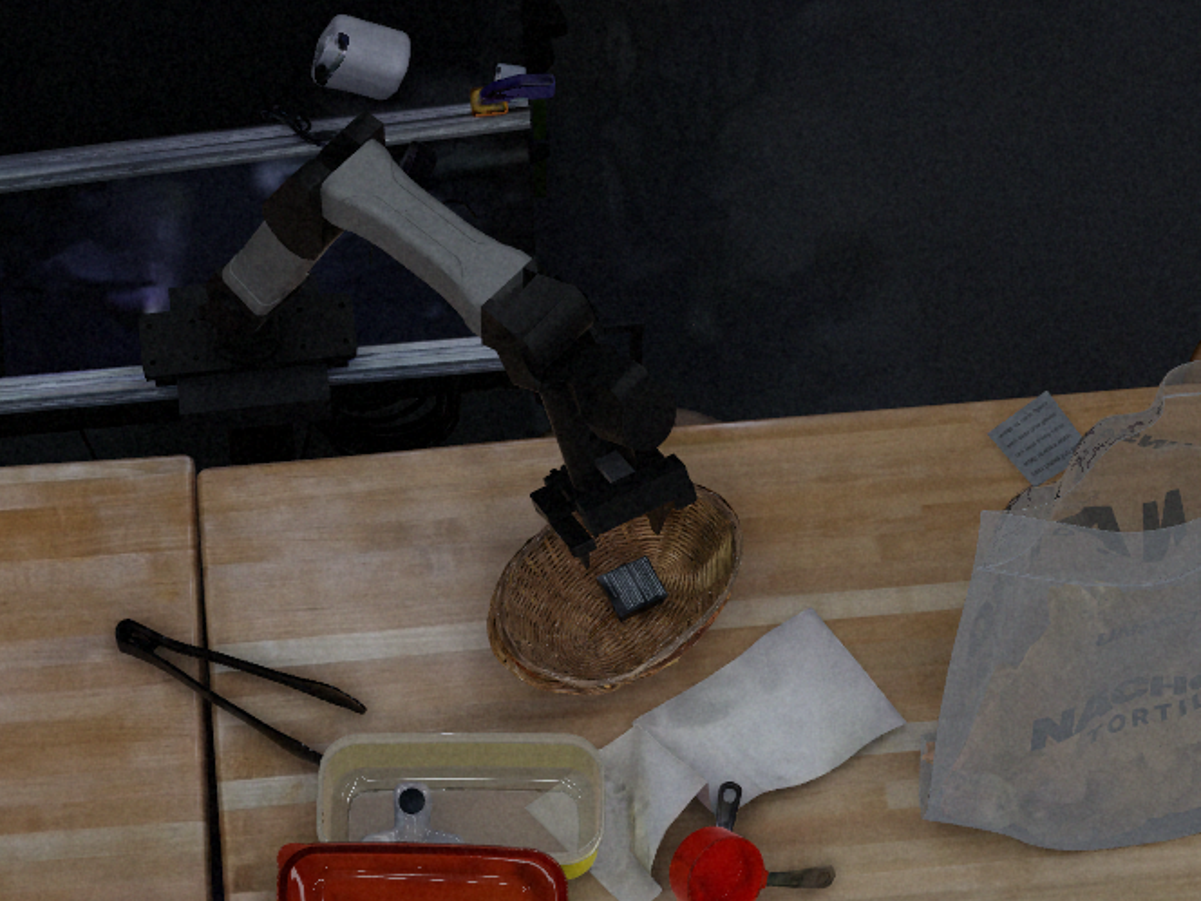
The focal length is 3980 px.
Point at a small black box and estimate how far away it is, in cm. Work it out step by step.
Position in the image: (635, 578)
Opposite edges: (608, 600), (658, 575)
Size in pixels = sqrt((658 - 608)**2 + (600 - 575)**2) = 56 px
Actual size ~ 4.8 cm
Distance = focal length * actual size / size in pixels = 3980 * 4.8 / 56 = 341.1 cm
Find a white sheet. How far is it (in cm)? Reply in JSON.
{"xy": [802, 688], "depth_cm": 340.0}
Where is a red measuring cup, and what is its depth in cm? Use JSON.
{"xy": [706, 874], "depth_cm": 326.8}
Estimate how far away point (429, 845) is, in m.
3.238
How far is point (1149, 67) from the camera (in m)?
4.912
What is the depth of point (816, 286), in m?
4.755
